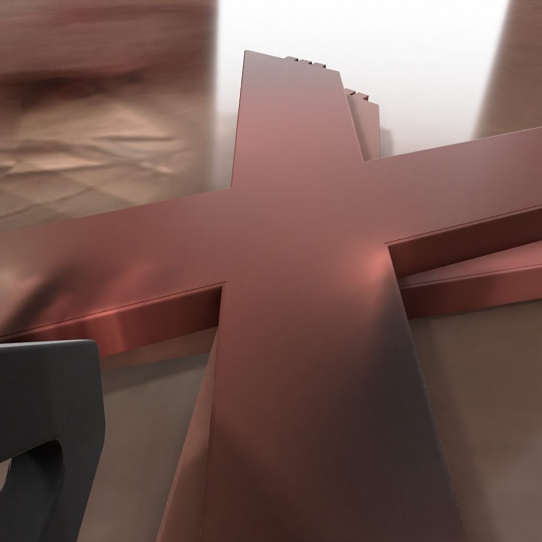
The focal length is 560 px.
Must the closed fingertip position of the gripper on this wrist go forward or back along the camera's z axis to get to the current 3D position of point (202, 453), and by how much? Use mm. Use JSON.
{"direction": "forward", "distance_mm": 19}

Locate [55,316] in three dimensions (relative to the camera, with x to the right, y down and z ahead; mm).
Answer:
(-40, 8, 104)

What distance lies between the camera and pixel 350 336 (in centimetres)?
10.0

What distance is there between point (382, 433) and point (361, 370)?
0.040 ft

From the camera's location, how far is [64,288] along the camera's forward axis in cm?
11.0

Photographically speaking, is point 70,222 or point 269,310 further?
point 70,222

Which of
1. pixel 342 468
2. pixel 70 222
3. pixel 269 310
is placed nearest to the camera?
pixel 342 468

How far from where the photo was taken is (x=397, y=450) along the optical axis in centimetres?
8.2

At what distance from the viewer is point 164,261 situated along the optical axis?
11.6 centimetres

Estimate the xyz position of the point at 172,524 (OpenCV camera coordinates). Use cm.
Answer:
(-1.5, 3.8, 8.5)

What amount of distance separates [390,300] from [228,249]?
0.036 meters

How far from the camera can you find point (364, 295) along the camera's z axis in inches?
4.25

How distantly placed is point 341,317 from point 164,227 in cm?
4.6

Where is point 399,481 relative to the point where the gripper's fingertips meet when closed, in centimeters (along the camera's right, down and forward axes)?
(1.0, 1.4, 0.4)

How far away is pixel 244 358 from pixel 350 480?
0.027 m

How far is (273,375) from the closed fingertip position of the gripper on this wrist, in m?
0.020

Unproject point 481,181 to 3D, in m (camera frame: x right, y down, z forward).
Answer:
(0.053, -0.022, 0.140)

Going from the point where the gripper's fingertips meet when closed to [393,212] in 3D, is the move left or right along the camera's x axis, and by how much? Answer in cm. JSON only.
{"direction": "right", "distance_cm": 2.0}

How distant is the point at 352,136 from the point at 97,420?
114mm

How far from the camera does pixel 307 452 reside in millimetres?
82

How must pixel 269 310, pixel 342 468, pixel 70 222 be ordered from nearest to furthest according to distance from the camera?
1. pixel 342 468
2. pixel 269 310
3. pixel 70 222

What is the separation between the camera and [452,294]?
0.430 ft

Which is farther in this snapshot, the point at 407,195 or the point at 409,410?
the point at 407,195

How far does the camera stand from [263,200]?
5.27 inches

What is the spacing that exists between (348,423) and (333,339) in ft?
0.057

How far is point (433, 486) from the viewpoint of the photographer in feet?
0.256

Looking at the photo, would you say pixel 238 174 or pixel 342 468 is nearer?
pixel 342 468
